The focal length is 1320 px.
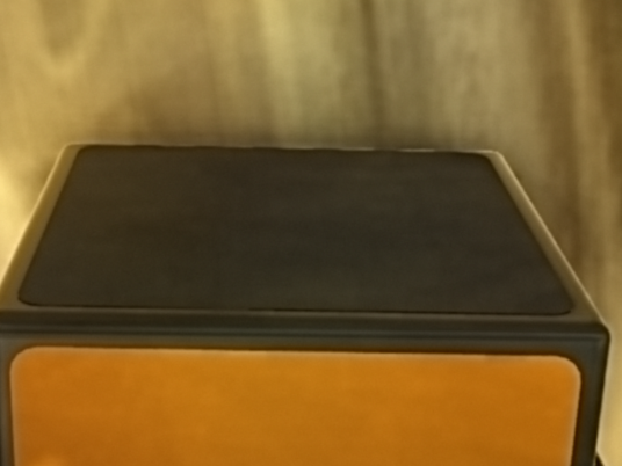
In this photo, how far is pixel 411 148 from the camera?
16.9 cm

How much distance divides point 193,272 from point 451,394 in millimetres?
26

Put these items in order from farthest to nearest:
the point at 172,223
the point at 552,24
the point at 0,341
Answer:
1. the point at 552,24
2. the point at 172,223
3. the point at 0,341

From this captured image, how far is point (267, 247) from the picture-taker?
0.127 m

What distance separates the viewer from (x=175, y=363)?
0.112 metres

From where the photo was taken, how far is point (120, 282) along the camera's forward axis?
118 millimetres

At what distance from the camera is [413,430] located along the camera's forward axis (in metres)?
0.115

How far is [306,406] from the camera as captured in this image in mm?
114

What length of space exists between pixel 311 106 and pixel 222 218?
1.42 inches

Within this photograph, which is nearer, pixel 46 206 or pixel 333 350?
pixel 333 350

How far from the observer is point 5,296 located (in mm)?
114

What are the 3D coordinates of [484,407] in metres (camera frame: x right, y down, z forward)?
(0.015, 0.015, 0.114)

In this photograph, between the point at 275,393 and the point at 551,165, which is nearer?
the point at 275,393

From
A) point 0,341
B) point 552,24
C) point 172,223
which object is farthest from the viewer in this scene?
point 552,24

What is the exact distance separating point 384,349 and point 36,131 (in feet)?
0.235

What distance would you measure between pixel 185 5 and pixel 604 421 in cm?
8.1

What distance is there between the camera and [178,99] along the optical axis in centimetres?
16.6

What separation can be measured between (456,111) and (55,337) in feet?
0.242

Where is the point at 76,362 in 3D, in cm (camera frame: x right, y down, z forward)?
(-2.0, 1.1, 11.1)

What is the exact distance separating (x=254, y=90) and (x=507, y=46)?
32 millimetres

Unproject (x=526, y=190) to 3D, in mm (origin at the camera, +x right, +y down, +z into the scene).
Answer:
(28, -5, 172)

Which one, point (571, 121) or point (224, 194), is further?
point (571, 121)

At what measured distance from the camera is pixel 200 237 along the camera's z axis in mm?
129
